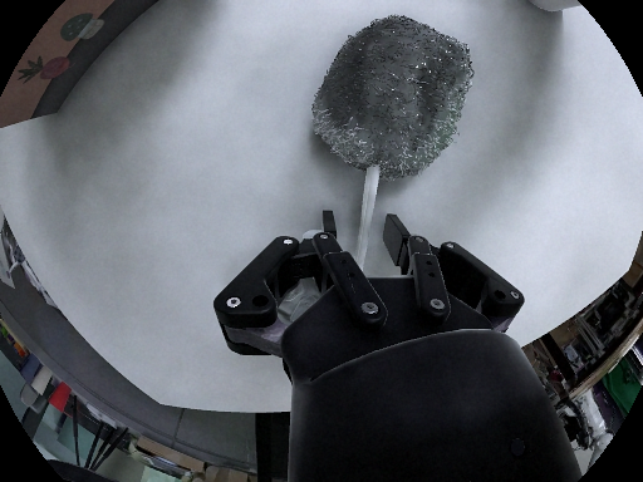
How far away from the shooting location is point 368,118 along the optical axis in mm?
102

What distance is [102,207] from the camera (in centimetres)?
17.0

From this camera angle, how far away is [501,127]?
0.14 meters

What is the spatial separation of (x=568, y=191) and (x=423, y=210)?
0.601 ft

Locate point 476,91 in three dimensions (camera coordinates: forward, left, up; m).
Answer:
(0.125, -0.111, 0.107)

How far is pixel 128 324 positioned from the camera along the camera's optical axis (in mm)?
256

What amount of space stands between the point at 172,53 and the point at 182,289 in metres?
0.21

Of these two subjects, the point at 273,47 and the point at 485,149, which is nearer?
the point at 273,47

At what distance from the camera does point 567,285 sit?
22.1 centimetres

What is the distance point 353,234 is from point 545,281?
0.889ft

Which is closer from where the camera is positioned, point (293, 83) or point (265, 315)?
point (265, 315)

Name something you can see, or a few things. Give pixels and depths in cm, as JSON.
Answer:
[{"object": "grey brush", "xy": [399, 127], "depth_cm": 10.3}]

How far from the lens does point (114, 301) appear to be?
0.23m

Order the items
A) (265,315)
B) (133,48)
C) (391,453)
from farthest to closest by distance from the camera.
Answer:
(133,48) > (265,315) > (391,453)

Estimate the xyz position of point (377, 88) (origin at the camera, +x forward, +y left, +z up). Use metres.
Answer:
(0.093, -0.025, 0.069)

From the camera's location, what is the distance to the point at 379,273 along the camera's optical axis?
7.94 inches

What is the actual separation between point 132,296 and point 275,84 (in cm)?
27.8

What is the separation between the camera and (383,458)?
0.086 feet
